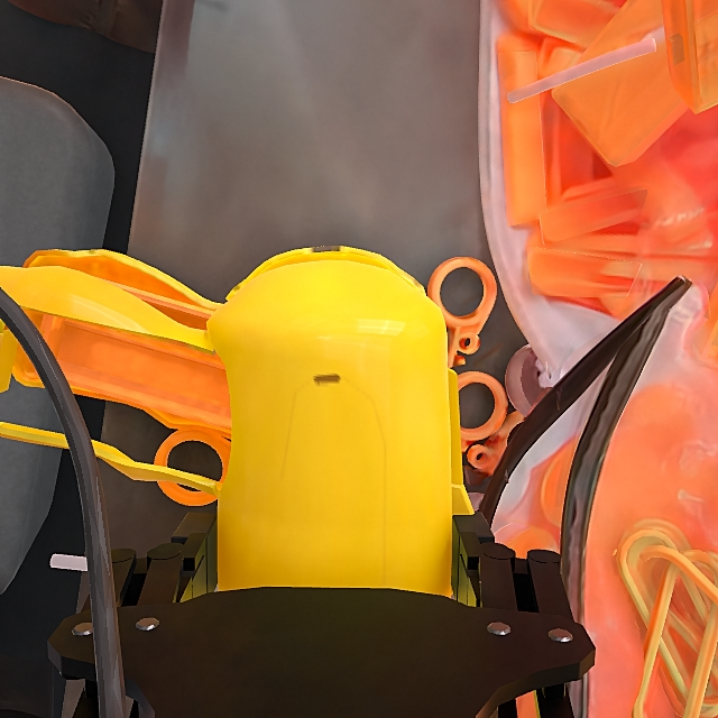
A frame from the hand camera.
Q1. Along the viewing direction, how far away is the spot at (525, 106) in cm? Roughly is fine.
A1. The spot at (525, 106) sits about 26 cm away.

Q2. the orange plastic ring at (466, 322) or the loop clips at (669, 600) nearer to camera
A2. Going with the loop clips.

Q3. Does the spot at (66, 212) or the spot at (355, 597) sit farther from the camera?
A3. The spot at (66, 212), by depth.

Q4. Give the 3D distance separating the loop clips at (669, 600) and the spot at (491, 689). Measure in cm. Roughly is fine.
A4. 12 cm or so.

